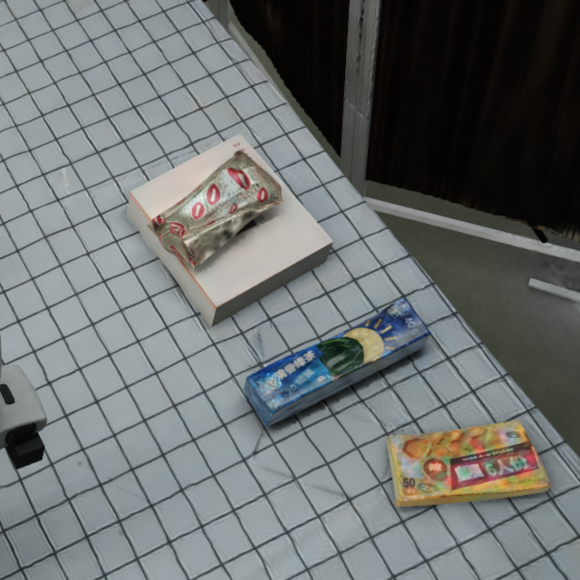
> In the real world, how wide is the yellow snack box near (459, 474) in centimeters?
around 8 centimeters
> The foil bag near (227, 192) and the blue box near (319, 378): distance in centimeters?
around 26 centimeters
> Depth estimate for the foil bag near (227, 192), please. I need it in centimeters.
around 134 centimeters
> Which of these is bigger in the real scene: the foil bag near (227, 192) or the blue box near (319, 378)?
the blue box
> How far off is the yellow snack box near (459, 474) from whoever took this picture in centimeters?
around 118 centimeters
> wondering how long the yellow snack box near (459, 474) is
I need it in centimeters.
around 16 centimeters
